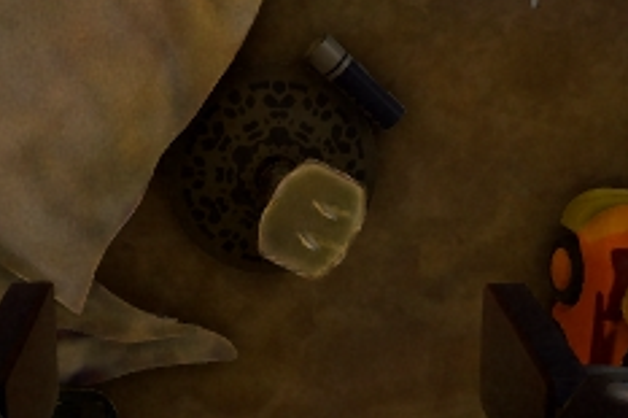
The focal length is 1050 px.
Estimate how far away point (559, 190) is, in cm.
49.0
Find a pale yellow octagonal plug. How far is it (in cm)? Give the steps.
Location: (322, 230)
Edges: (287, 269), (336, 170)
Span in the image = √((336 - 287)² + (269 - 170)²) = 110 px
Real span ≈ 4.0 cm
Depth = focal length × real span / span in the image = 1050 × 4.0 / 110 = 38.2 cm
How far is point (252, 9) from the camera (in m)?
0.446
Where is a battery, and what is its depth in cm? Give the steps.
Location: (378, 109)
Edges: (312, 42), (395, 121)
Span in the image = √((395 - 312)² + (121 - 42)²) = 115 px
Real span ≈ 5.1 cm
Depth = focal length × real span / span in the image = 1050 × 5.1 / 115 = 46.6 cm
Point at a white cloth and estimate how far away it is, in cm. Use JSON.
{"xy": [109, 66], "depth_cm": 41.4}
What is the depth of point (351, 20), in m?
0.464
